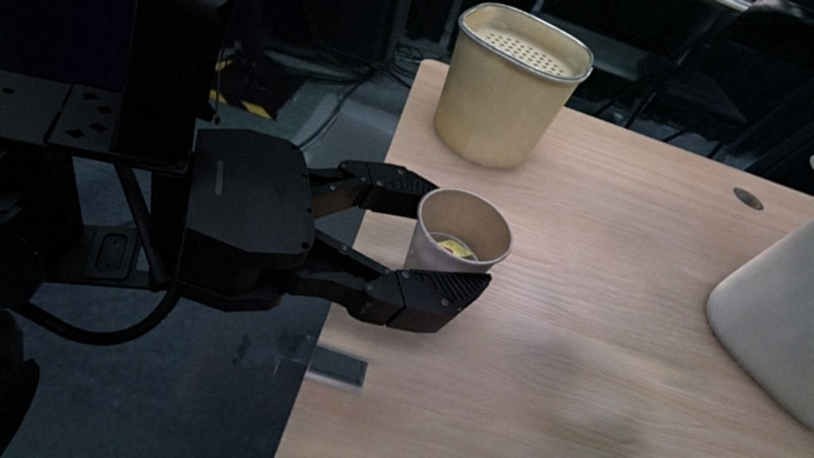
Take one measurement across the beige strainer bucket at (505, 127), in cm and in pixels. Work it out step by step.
True span ≈ 12.7 cm
Opposite edges: (445, 80), (551, 122)
Span in the image = √((551 − 445)² + (122 − 80)²) = 114 px
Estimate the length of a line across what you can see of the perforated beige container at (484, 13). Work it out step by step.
True span ≈ 14.8 cm
Opposite edges: (467, 9), (588, 70)
Span in the image = √((588 − 467)² + (70 − 9)²) = 136 px
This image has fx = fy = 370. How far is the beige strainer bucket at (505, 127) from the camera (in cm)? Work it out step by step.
Depth = focal length × true span ÷ span in the image = 370 × 12.7 ÷ 114 = 41.2 cm
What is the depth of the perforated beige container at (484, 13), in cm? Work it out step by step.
Depth = focal length × true span ÷ span in the image = 370 × 14.8 ÷ 136 = 40.3 cm
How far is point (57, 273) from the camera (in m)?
0.188
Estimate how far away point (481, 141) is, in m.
0.419
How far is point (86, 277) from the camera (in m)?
0.192
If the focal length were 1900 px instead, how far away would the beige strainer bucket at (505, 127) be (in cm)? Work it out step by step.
Depth = focal length × true span ÷ span in the image = 1900 × 12.7 ÷ 114 = 211.7 cm
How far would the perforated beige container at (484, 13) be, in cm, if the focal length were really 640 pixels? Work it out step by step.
Depth = focal length × true span ÷ span in the image = 640 × 14.8 ÷ 136 = 69.6 cm
